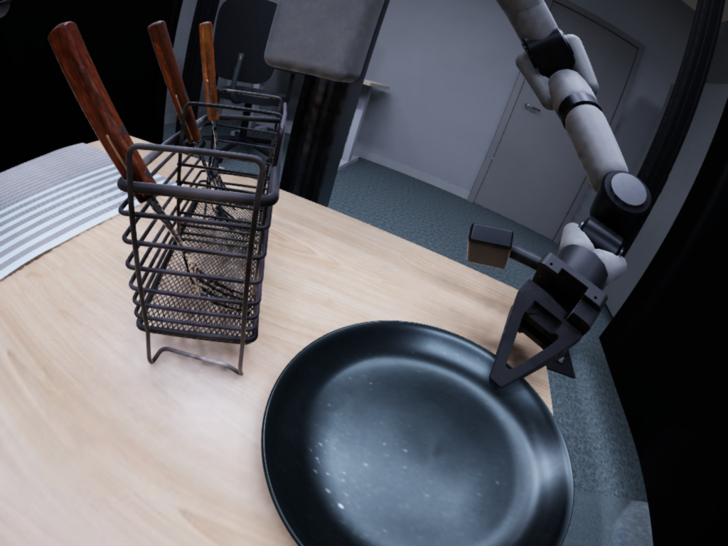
Input: Quick one: depth of the black wire utensil basket at <252, 198> in mm?
Output: About 144 mm.
Input: Please tell me the depth of the fork at <72, 43> as seen from the camera. Use mm.
Output: Looks like 76 mm.
Input: Tell me how far into the scene the spot at pixel <11, 126> sits, measured from the camera. Use mm.
Output: That's 650 mm.
Input: The spot at pixel <672, 280> vs the spot at pixel <528, 473>: how much deeper into the scene is the first in mm?
Output: 704 mm farther.
Input: how much further back is the spot at pixel <576, 471> compared to the spot at pixel <440, 379>
Use mm.
Output: It's 598 mm farther away.
